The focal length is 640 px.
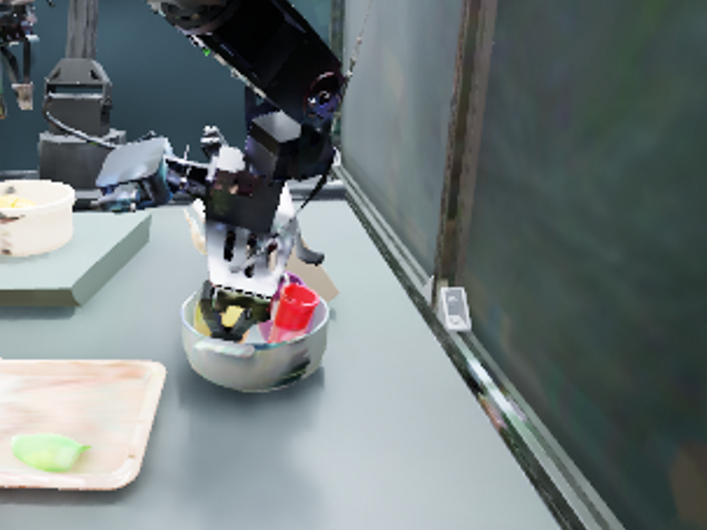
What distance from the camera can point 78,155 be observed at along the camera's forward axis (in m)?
0.864

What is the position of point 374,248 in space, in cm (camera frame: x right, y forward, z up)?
(1.8, 80.0, 1.9)

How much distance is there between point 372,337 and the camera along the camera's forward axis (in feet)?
1.933

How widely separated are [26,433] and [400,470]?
258 millimetres

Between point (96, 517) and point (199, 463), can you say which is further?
point (199, 463)

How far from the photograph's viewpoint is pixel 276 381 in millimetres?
473

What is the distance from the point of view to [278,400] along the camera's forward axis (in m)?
0.484

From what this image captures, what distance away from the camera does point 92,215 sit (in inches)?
30.23

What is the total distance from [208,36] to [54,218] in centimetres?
43.1

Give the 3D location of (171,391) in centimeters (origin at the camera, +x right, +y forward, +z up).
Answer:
(-14.4, 48.2, -10.0)

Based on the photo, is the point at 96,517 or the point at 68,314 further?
the point at 68,314

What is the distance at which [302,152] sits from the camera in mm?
393

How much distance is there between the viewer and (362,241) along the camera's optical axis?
82.1 centimetres

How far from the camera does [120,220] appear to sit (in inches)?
29.72

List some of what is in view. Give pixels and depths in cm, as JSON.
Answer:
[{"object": "red cup", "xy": [288, 328], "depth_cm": 46.9}, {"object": "pink tray", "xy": [17, 398], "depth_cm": 44.9}, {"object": "grey rectangular block", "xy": [40, 281], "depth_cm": 58.0}, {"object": "grey bowl", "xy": [250, 370], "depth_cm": 46.1}]

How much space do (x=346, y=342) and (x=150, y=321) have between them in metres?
0.187

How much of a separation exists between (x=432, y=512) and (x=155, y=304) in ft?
1.147
